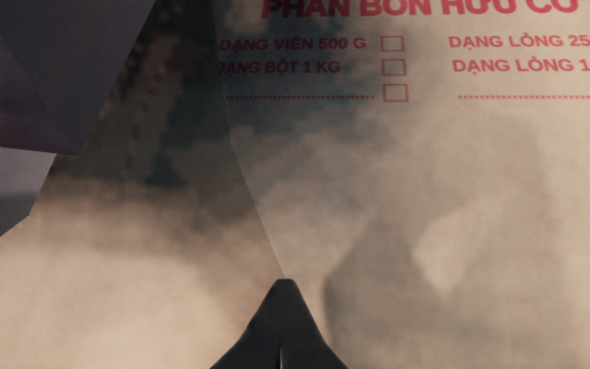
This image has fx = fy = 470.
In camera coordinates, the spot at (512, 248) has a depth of 0.132 metres.
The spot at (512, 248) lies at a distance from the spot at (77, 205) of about 0.129 metres.
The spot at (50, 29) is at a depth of 0.073 metres.
